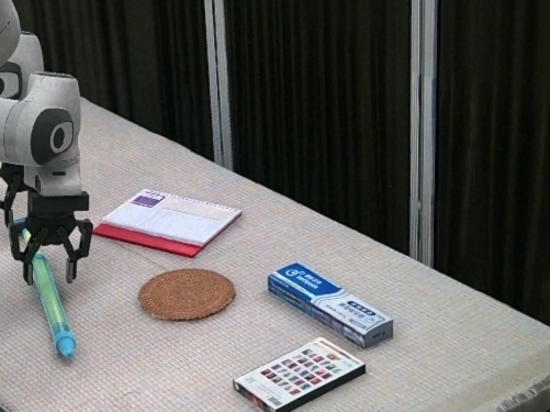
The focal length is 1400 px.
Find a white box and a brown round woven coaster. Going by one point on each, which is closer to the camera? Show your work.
White box: at (299, 383), depth ~ 200.0 cm
Brown round woven coaster: at (169, 289), depth ~ 228.0 cm
Compare the depths: 200.0 < 228.0
Closer: white box
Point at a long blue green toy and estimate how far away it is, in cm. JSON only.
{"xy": [52, 309], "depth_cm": 221.8}
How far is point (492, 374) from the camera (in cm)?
200.5
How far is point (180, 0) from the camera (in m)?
3.047
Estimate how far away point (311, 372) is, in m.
2.020
